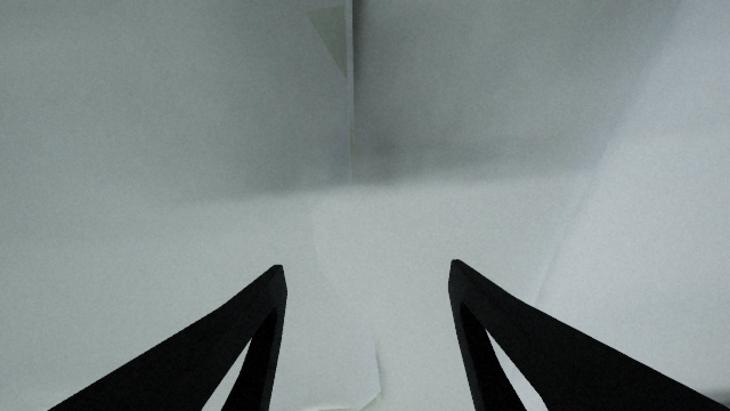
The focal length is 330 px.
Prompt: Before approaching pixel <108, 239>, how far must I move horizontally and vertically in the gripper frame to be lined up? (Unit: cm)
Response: Aligning the claw with pixel <108, 239> in the tool frame takes 13.0cm to the left and 1.7cm down.

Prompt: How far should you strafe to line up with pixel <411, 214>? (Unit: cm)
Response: The arm's lateral step to align the jaws with pixel <411, 214> is 2.3cm to the right.

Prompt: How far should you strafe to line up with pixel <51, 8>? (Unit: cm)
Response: The arm's lateral step to align the jaws with pixel <51, 8> is 11.0cm to the left.

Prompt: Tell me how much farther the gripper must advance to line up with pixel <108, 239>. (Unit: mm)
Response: Ignoring sideways offset, pixel <108, 239> is ahead of the fingertips along the tool axis by 47mm.

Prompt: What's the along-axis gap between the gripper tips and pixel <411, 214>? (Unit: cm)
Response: Along the gripper's pointing direction, pixel <411, 214> lies ahead of the fingertips by 5.0cm.

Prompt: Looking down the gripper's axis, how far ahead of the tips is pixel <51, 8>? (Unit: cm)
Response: Only counting the approach direction, pixel <51, 8> is forward of the fingertip plane by 4.5cm.

